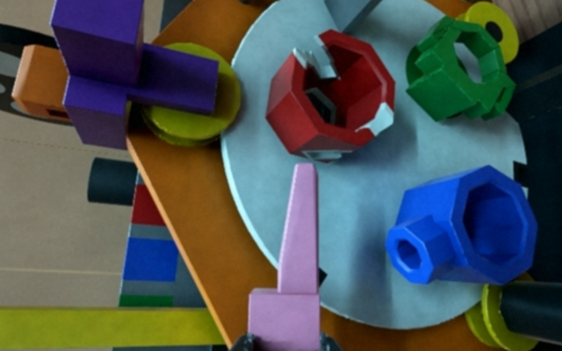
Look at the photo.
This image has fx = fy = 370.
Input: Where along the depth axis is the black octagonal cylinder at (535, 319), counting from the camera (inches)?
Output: Looks like 5.4 inches.
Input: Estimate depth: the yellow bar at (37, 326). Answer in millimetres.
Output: Maybe 120 millimetres.
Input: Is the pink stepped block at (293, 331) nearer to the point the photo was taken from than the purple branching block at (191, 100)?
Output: Yes.
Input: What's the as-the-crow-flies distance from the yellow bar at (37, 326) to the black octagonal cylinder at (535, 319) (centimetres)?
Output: 17.3 centimetres
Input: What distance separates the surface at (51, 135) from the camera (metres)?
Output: Depth: 0.432 metres.
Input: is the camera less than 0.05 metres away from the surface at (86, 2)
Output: No.
